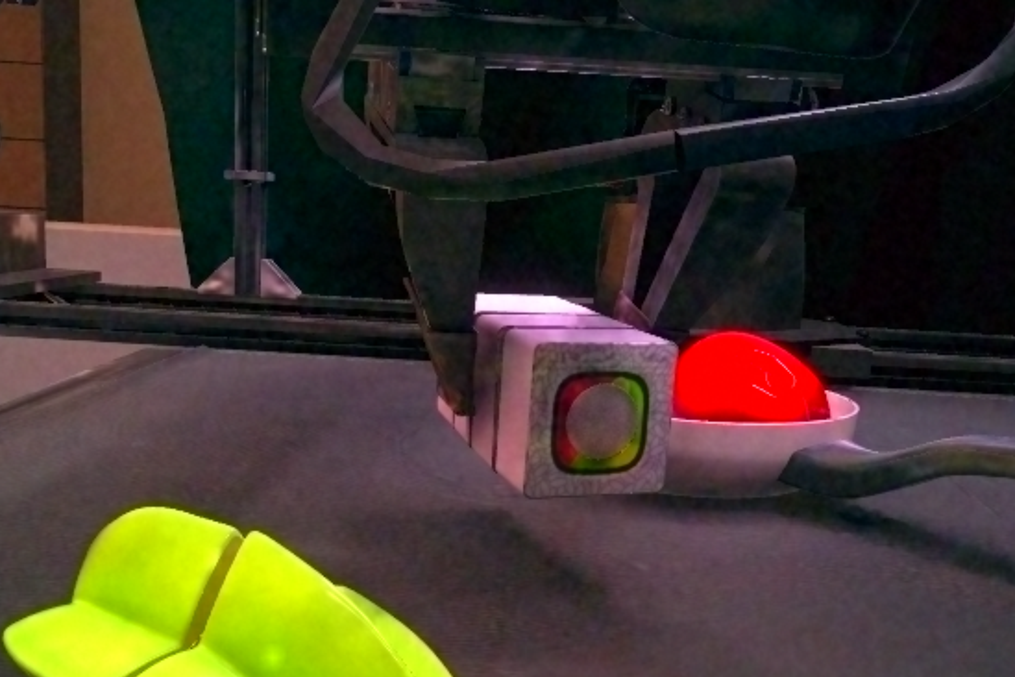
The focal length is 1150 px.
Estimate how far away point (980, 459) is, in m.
0.331
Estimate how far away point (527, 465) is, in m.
0.266
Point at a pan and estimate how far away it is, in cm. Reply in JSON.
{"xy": [716, 459], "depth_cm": 36.5}
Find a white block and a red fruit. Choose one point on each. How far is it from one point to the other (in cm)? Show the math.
White block: pixel (596, 422), depth ~ 26.8 cm
Red fruit: pixel (801, 378), depth ~ 37.7 cm
Gap across the image ~ 7.9 cm
Depth gap = 37.7 - 26.8 = 10.9 cm
Total distance = sqrt(gap across the image**2 + depth gap**2) = sqrt(7.9**2 + 10.9**2) = 13.5 cm
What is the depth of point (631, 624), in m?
0.267
